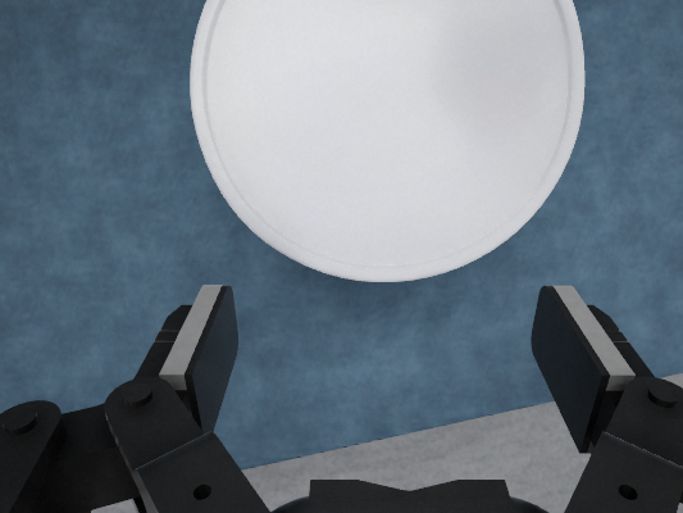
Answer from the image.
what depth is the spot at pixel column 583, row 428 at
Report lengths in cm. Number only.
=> 11.1
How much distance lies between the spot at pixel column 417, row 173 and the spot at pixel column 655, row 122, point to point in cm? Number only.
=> 12.7
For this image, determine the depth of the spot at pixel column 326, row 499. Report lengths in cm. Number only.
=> 8.1
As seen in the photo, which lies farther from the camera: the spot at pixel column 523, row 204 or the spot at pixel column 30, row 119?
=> spot at pixel column 30, row 119
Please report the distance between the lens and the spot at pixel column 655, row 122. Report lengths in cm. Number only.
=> 20.2
